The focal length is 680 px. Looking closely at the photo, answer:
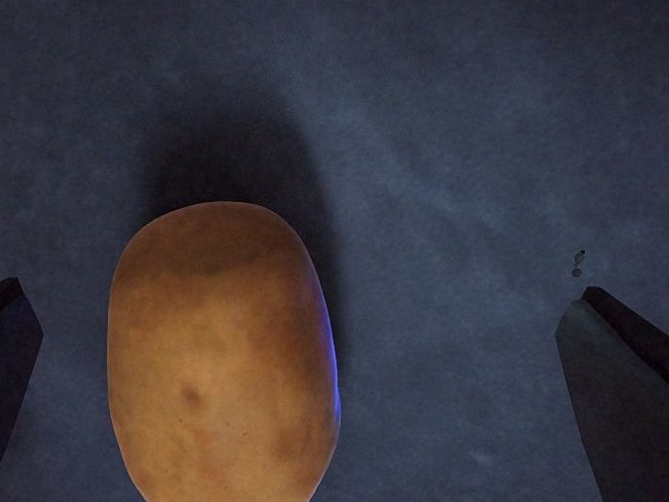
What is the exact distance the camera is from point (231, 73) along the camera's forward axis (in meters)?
0.172

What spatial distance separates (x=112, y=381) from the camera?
6.12 inches

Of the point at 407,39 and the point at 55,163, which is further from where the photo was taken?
the point at 55,163

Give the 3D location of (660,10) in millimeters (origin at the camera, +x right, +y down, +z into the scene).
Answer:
(72, -53, 150)

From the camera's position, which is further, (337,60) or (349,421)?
(349,421)

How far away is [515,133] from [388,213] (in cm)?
3.8

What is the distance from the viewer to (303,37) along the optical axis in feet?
0.542

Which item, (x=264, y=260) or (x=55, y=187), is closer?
(x=264, y=260)

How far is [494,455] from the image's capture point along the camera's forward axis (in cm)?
20.7

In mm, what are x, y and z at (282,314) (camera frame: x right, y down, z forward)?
(-11, 14, 147)

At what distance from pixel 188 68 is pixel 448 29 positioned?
0.066 meters

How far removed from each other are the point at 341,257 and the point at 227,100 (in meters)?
0.052

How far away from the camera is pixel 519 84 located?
161 millimetres

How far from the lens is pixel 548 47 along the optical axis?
0.514 feet

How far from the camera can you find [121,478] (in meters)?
0.238

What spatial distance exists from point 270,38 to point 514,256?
0.276 feet

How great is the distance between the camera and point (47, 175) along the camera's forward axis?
0.634ft
